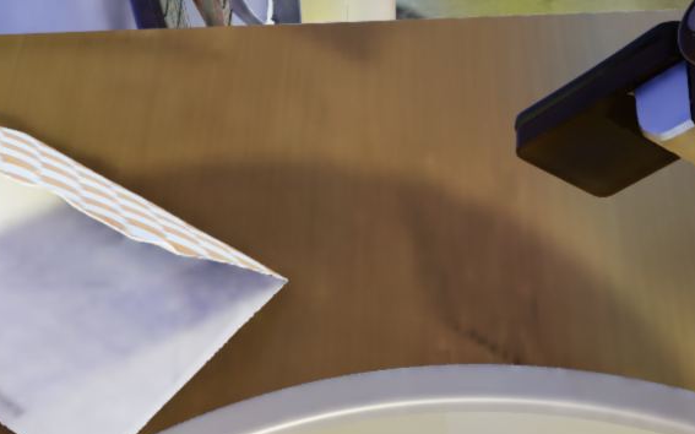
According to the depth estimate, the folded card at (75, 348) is three hundred eleven millimetres from the camera.
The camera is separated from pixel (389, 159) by three hundred forty-eight millimetres.
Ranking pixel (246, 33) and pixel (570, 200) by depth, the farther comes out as pixel (246, 33).
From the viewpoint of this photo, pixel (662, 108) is two hundred one millimetres away.
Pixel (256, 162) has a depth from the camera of three hundred fifty-one millimetres.
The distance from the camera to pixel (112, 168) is three hundred fifty-three millimetres.
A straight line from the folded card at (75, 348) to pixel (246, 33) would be one hundred seventeen millimetres long.
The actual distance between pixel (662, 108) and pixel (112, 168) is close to one hundred eighty-six millimetres.
